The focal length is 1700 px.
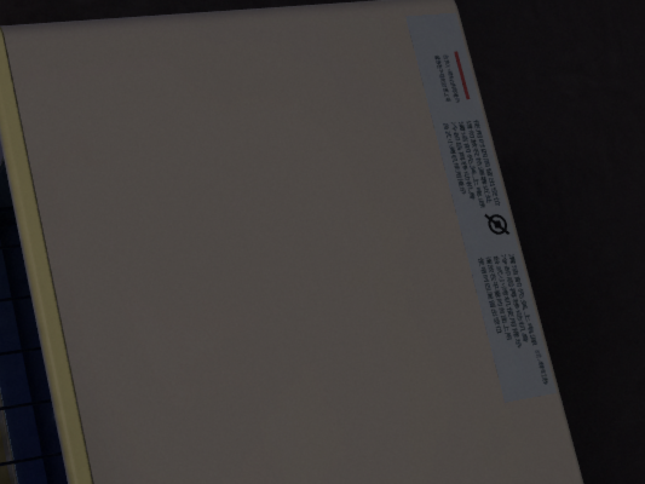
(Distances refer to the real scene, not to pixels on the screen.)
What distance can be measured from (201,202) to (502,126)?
0.341 meters

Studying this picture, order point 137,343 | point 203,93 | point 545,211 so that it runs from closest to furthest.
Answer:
point 137,343 < point 203,93 < point 545,211

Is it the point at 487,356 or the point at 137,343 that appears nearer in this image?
the point at 137,343

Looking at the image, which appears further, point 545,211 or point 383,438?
point 545,211

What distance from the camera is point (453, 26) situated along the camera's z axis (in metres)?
0.699

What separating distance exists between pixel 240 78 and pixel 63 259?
0.341 feet

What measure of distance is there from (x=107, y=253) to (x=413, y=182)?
0.424 ft

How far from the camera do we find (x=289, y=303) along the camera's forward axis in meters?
0.636

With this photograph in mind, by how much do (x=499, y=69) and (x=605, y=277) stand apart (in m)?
0.130

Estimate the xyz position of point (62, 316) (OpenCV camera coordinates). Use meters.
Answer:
(-0.092, 0.026, 0.602)

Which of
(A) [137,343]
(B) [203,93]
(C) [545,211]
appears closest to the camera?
(A) [137,343]

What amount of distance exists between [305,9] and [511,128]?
0.945 feet

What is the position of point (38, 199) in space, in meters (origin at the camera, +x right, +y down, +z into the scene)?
(-0.102, -0.015, 0.611)

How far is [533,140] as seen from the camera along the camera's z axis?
3.098 ft

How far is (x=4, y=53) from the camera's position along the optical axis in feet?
2.045

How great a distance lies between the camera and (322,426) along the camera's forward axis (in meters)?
0.626

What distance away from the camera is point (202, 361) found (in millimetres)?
616

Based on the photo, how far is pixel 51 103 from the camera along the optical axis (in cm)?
62.4

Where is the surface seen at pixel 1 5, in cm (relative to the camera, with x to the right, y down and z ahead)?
(-16.0, -11.8, 85.1)

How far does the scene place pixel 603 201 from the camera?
3.115 feet

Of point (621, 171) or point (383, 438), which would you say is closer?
point (383, 438)

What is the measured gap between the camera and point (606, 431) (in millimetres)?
906

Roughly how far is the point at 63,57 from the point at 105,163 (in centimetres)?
4.3
